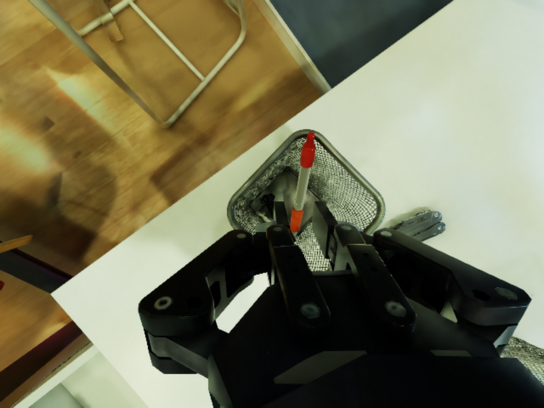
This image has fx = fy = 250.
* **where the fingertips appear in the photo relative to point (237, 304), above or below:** Above.
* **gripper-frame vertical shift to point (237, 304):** Down 6.0 in.
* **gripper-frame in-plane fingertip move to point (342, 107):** Right 3.1 in; up 2.6 in.
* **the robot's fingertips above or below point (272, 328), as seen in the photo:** Above.
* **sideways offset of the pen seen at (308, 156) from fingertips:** Right 0.5 in.
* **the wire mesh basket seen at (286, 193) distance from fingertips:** 4.9 in.
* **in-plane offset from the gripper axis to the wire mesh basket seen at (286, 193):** Right 0.2 in; down 1.1 in.
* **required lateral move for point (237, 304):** Left.
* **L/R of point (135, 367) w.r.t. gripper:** Left.
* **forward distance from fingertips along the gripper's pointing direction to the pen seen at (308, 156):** 1.4 in.
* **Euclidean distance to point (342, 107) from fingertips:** 7.6 in.
